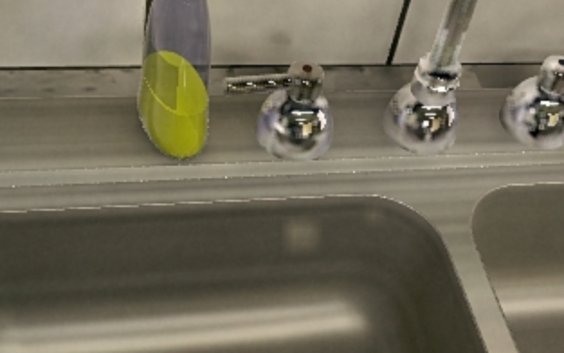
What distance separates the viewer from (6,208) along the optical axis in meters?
0.63

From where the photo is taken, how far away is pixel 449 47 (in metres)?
0.66

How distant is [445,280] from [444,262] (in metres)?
0.01

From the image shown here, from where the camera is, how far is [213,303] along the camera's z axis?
728 millimetres

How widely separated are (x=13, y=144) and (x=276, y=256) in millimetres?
209

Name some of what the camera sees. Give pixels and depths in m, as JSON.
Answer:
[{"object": "faucet handle", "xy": [554, 81], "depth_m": 0.705}, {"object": "dish soap bottle", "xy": [179, 17], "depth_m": 0.589}]

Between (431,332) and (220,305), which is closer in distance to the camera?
(431,332)

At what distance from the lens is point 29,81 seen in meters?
0.71

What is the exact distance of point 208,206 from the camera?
661mm

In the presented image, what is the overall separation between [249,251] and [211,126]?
97 mm

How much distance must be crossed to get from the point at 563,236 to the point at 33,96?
43.8 centimetres

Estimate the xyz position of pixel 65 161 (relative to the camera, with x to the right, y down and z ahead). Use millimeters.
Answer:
(-150, -11, 654)

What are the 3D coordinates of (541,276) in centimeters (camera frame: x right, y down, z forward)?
(22.1, 8.5, 79.4)

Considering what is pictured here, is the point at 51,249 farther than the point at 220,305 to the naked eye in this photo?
No

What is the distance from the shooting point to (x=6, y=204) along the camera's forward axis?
24.85 inches

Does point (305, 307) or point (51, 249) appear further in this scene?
point (305, 307)

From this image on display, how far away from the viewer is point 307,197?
67.5 cm

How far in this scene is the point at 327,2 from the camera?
2.356ft
